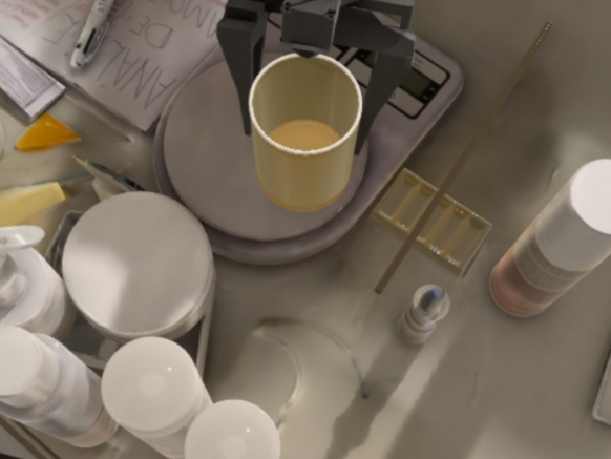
Query: How far back from the lens is the yellow cup seen at (313, 166) in metres? Return JSON.
Result: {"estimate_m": 0.519}
Query: Is pixel (5, 424) nearer to the point the photo was taken from than pixel (373, 335)? Return JSON.
Result: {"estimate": false}
Query: Checking: how far is pixel (222, 30) from my camera right now in metres? Return JSON.
Result: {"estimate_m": 0.490}
Query: Is pixel (421, 342) less than 2 m out from the lens? Return JSON.
Result: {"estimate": true}
Query: Range to pixel (374, 254) in metres? Return JSON.
Result: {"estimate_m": 0.651}
Query: From the camera, how far is pixel (26, 183) in metres? Return JSON.
Result: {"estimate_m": 0.660}
Query: Give me the depth of pixel (8, 264). Use metres. Return JSON.
Result: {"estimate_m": 0.484}
Query: Give the 3D distance separating pixel (222, 30) and the yellow cup seen at (313, 166). Use metres. Return JSON.
Result: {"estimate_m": 0.095}
